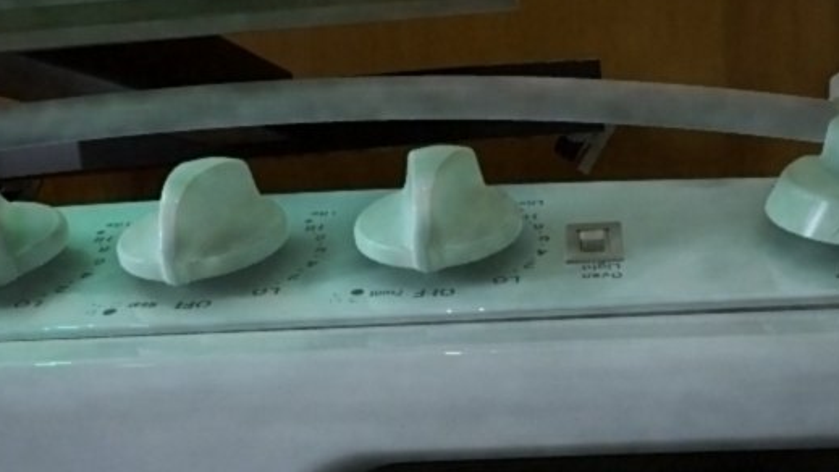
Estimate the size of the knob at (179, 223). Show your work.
True span ≈ 4.8 cm
Opposite edges: (118, 240), (272, 200)
Span in pixels = sqrt((272 - 118)^2 + (240 - 200)^2) = 159 px
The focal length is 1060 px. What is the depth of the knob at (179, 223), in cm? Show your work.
Distance = focal length * true span / span in pixels = 1060 * 4.8 / 159 = 32.0 cm
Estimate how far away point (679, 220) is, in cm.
34.0
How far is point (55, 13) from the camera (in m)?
0.40
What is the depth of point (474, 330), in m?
0.29
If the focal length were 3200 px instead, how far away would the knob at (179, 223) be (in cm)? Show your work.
Distance = focal length * true span / span in pixels = 3200 * 4.8 / 159 = 96.6 cm
